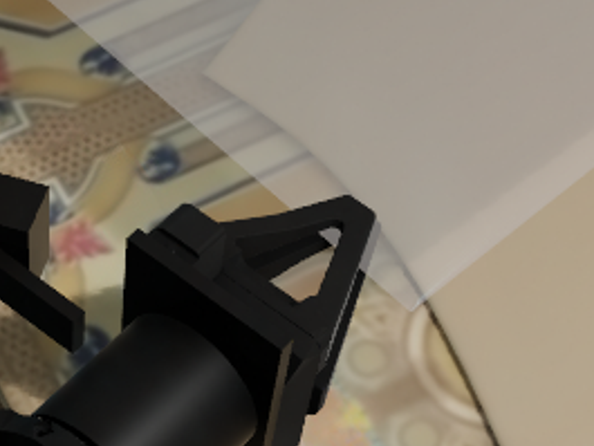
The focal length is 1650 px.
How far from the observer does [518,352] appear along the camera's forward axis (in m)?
0.71

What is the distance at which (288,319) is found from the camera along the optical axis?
1.832 feet

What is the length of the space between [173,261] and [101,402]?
0.05m

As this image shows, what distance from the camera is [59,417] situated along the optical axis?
20.59 inches

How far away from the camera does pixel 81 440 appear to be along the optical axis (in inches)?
20.52

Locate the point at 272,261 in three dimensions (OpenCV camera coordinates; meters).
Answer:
(-0.009, 0.014, 0.606)

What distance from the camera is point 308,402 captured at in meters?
0.58

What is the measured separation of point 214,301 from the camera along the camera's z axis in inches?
20.73

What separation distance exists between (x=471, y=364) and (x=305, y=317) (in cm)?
17.2

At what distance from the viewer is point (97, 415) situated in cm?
52.2

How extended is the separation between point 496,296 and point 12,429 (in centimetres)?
27.5

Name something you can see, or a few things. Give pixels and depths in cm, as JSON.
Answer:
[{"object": "clear plastic bag", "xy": [521, 7], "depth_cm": 70.0}]

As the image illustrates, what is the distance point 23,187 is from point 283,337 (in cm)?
12.2

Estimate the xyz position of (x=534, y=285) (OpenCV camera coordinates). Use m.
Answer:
(0.106, 0.028, 0.732)

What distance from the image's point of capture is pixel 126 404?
52.5 cm
